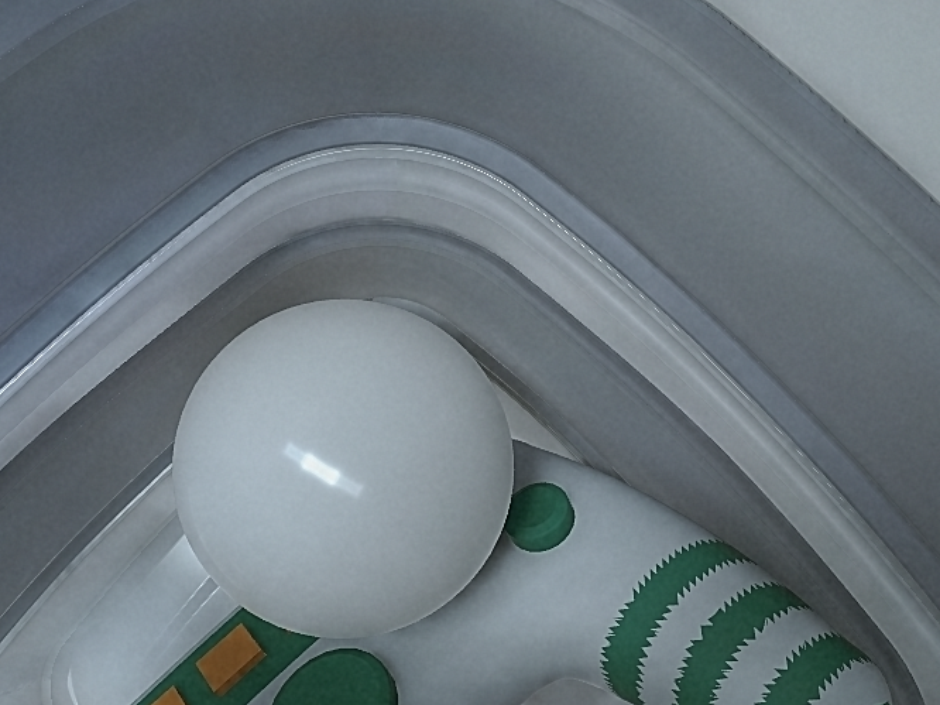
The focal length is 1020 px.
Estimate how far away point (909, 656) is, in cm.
18.0
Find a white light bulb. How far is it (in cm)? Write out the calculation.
Position in the image: (360, 416)
Edges: (172, 469), (513, 469)
Span in pixels = 513 − 172 = 341 px
True span ≈ 5.6 cm
Depth = focal length × true span ÷ span in pixels = 1020 × 5.6 ÷ 341 = 16.8 cm
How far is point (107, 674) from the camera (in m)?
0.25
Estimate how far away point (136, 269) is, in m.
0.15
